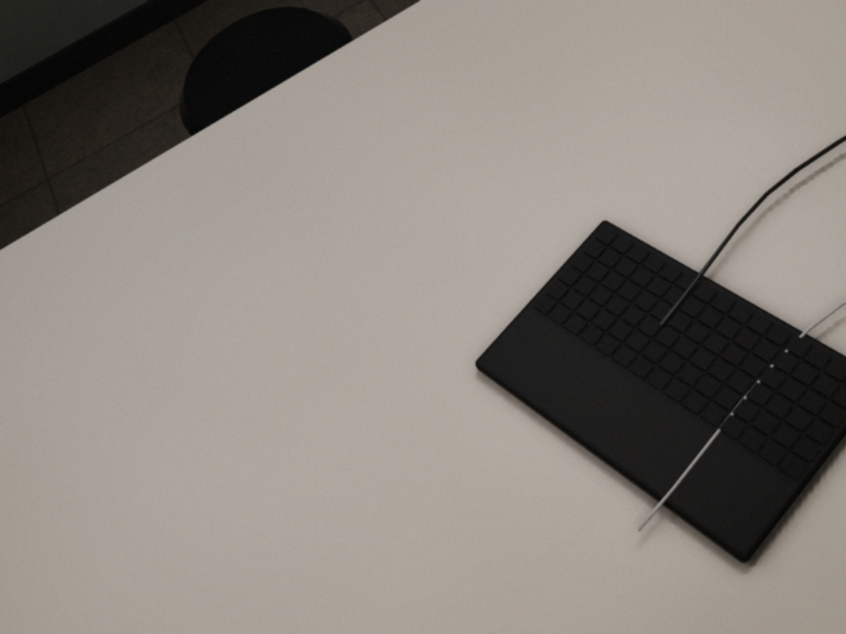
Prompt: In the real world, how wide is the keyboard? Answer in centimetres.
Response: 19.9

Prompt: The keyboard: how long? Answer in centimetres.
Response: 29.6

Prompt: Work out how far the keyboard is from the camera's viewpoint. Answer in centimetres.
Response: 71.2

